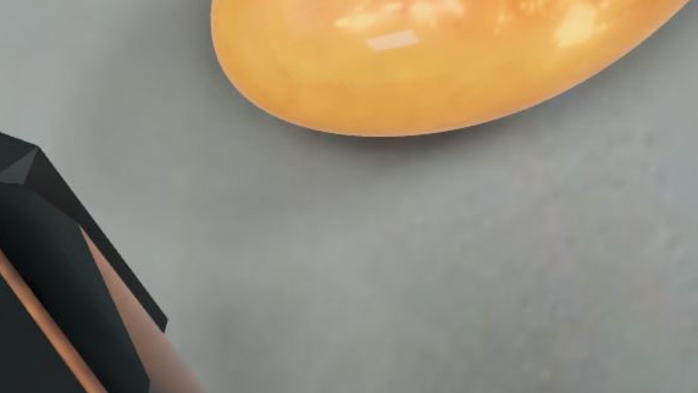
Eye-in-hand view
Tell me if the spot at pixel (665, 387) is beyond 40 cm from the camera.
no
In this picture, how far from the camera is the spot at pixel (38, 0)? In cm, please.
Maybe 18.6 cm.
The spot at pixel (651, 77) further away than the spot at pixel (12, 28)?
yes
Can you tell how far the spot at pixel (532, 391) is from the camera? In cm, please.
Maybe 20.5 cm.
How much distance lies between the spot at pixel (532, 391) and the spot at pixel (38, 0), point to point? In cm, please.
Around 12.3 cm, point to point.
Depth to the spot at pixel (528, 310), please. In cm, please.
20.6 cm from the camera.
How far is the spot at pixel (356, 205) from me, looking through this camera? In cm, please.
Its depth is about 19.9 cm.
